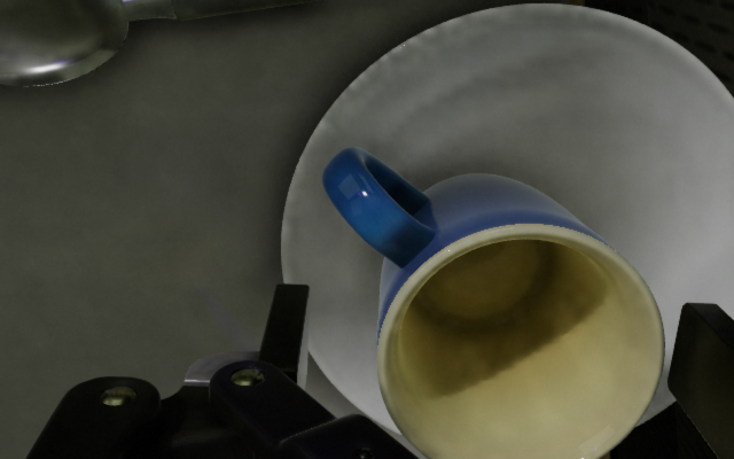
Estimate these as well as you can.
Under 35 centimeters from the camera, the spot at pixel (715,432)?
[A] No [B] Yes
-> [B]
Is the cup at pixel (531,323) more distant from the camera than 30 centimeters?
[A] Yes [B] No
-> [B]
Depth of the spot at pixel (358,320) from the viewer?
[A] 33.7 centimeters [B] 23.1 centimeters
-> [B]
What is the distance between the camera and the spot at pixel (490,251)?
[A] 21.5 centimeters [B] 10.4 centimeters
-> [A]
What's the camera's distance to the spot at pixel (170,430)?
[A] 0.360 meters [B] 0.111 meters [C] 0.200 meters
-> [B]
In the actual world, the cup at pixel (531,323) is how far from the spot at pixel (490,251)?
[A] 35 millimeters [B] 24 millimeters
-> [B]
